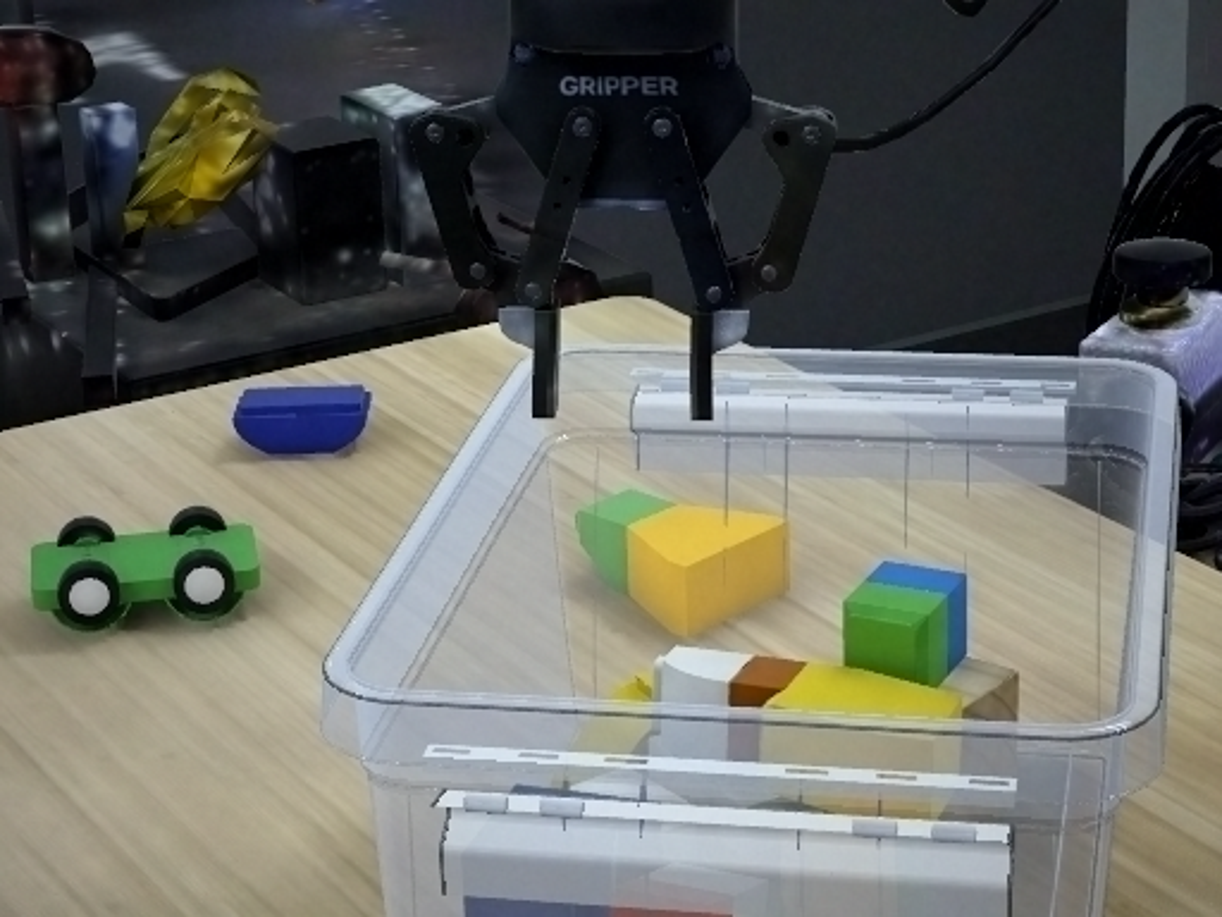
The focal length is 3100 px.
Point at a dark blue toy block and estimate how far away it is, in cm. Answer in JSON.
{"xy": [349, 409], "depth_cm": 148.1}
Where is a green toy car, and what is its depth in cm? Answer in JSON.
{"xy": [196, 555], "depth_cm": 129.3}
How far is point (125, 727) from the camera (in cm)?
121.5
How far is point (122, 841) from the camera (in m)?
1.126
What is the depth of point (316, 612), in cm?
131.2
